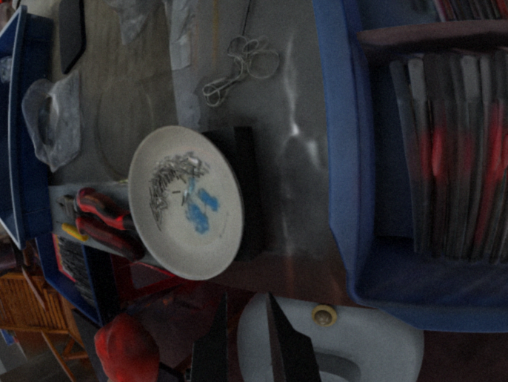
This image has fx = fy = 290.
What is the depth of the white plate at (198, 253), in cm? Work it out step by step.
Real size ≈ 12.2 cm
Edge pixels: (161, 127), (211, 278)
Size in the image = √((211 - 161)² + (278 - 127)²) = 159 px
Distance = focal length × real size / size in the image = 290 × 12.2 / 159 = 22.3 cm
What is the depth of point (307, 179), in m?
0.207
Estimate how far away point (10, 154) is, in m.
0.377
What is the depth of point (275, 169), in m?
0.221
